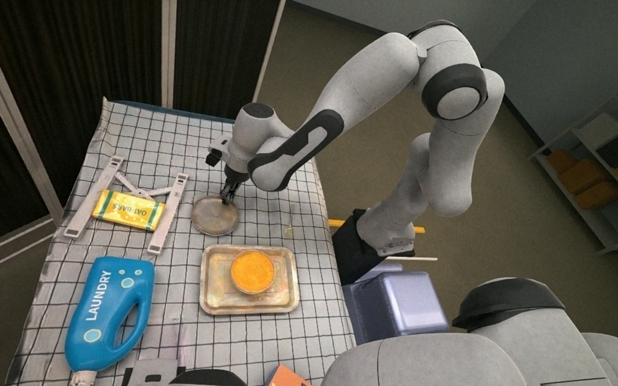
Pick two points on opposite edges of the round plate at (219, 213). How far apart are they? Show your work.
Real size: about 13.8 cm
Opposite edges: (190, 215), (239, 215)
Apparent size = 239 - 190 = 49 px
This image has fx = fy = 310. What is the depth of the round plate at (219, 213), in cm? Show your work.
Depth = focal length * real size / apparent size = 310 * 13.8 / 49 = 87.3 cm
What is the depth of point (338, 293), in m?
0.909
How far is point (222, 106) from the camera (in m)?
1.607
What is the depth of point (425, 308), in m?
0.954
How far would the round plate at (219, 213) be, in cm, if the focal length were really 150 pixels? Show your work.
Depth = focal length * real size / apparent size = 150 * 13.8 / 49 = 42.2 cm
